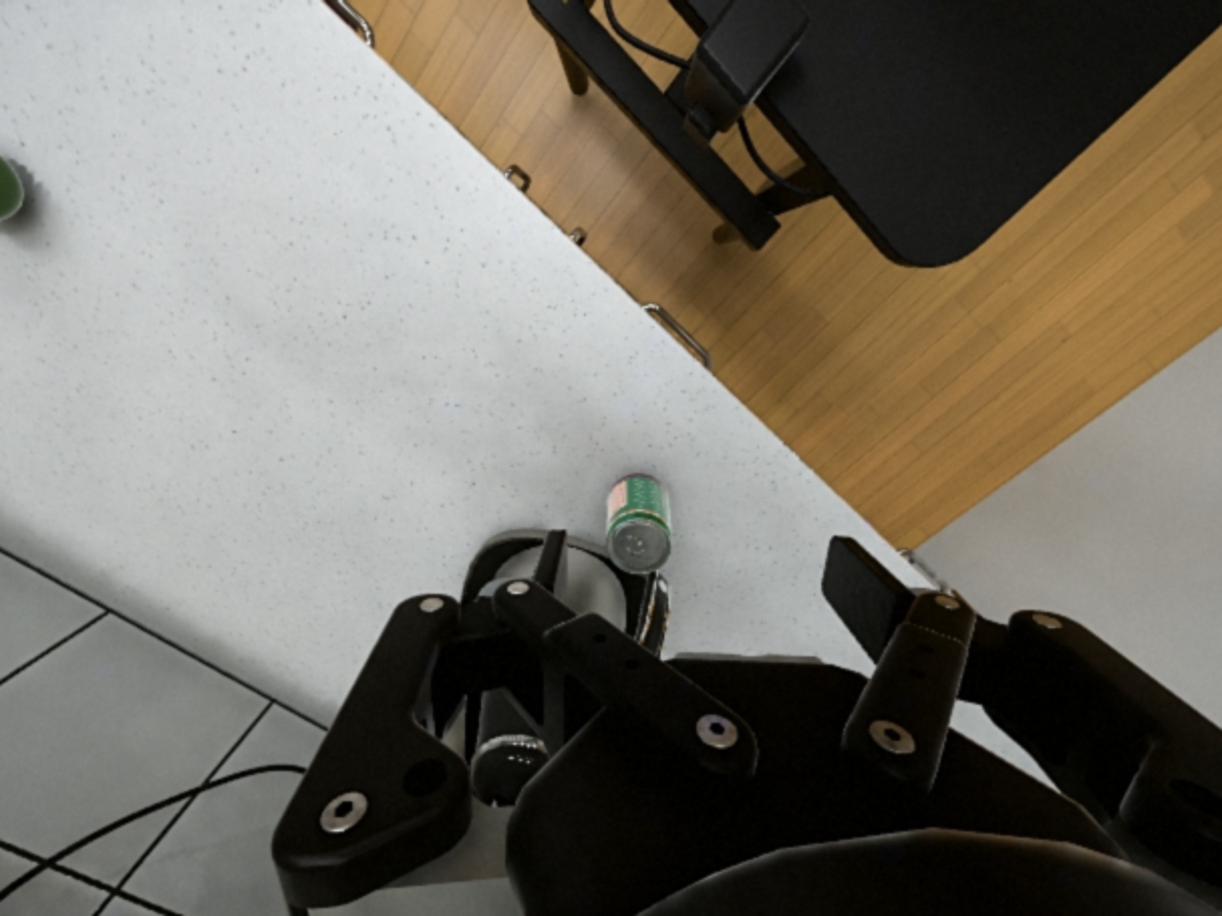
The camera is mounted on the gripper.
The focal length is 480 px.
- How wide is the green can from the gripper's point of view in millimeters?
- about 50 millimeters
